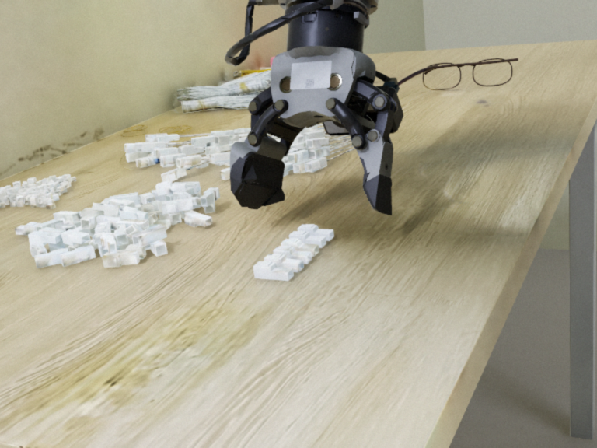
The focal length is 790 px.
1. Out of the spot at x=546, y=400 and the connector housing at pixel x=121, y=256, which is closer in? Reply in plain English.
Looks like the connector housing at pixel x=121, y=256.
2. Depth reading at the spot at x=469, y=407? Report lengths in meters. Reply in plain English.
It's 1.64 m away.
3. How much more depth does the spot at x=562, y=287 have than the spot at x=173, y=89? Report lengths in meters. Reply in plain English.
The spot at x=562, y=287 is 0.92 m farther back.
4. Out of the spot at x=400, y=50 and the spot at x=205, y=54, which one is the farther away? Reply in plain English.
The spot at x=400, y=50.
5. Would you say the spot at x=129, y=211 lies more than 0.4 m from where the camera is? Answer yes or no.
yes
